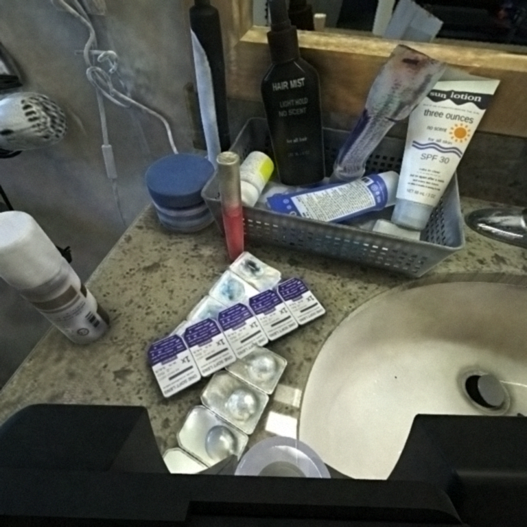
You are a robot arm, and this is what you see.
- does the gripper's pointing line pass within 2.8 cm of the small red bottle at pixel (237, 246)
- Nope.
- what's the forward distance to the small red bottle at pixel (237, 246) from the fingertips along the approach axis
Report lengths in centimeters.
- 18.5 cm.
